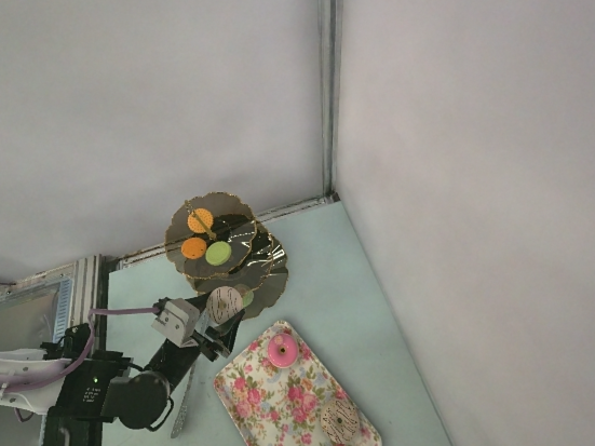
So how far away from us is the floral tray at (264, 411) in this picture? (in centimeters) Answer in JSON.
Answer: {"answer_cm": 56.5}
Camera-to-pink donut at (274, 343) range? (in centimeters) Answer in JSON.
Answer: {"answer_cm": 60.0}
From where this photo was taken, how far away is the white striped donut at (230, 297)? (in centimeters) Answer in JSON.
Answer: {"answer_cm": 48.6}
